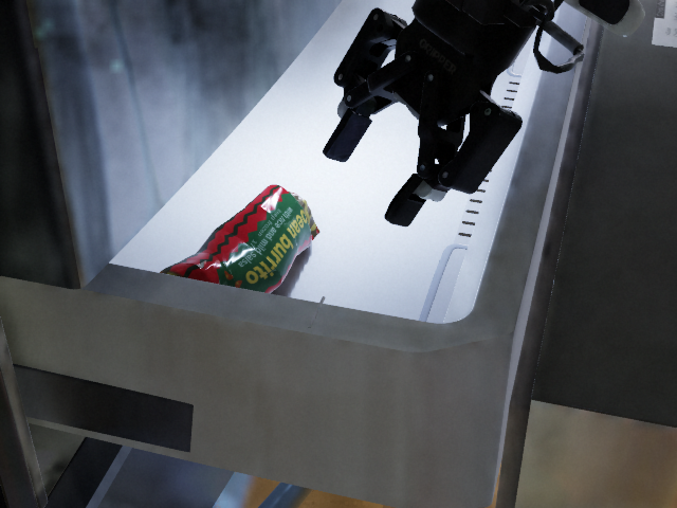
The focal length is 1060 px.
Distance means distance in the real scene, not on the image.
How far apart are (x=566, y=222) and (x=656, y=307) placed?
0.262 feet

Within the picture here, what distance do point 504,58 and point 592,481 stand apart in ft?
0.92

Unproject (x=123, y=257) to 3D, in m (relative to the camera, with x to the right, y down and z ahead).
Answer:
(-0.166, 0.003, 0.817)

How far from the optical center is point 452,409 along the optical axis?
579mm

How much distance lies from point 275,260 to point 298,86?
0.32 m

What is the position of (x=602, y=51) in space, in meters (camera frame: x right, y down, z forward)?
(0.188, -0.144, 0.756)

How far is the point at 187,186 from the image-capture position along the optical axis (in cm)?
89.6

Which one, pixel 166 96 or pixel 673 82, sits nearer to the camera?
pixel 166 96

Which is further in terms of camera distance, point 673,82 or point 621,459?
point 673,82

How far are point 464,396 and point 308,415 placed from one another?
0.302 ft

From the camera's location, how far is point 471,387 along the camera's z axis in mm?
570

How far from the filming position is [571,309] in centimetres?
53.1

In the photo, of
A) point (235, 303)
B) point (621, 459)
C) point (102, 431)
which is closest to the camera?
point (621, 459)

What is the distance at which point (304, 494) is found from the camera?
2.716 ft

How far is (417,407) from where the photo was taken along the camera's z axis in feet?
1.90

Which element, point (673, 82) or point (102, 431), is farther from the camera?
point (673, 82)

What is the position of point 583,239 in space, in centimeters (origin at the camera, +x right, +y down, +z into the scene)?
(13.3, -0.8, 57.7)

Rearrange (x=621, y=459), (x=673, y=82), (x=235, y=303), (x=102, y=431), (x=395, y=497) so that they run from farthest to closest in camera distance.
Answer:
(x=673, y=82), (x=102, y=431), (x=395, y=497), (x=235, y=303), (x=621, y=459)

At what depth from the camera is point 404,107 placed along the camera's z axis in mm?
1005

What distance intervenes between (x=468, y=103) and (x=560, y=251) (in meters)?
0.14

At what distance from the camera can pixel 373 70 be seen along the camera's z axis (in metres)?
0.75

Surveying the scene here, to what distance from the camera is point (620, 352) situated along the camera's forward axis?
505mm

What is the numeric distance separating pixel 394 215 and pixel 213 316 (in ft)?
0.54
